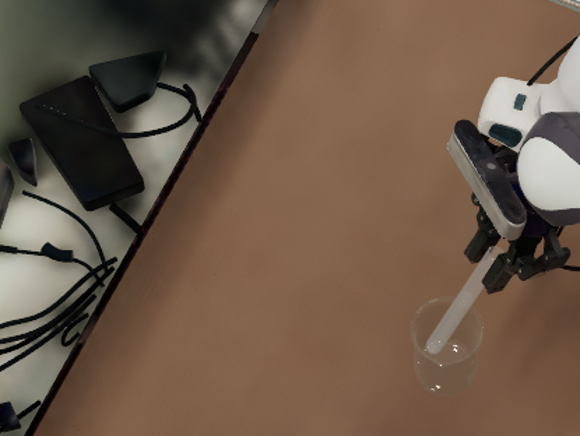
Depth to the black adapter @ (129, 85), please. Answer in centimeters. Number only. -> 263
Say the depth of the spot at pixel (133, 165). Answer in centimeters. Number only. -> 258
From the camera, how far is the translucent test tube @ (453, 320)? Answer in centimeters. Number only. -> 236
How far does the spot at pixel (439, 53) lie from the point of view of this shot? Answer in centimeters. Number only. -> 266
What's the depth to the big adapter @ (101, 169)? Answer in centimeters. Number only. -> 258
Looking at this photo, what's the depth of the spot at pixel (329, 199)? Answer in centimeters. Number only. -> 258
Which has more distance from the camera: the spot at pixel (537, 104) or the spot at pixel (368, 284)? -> spot at pixel (368, 284)
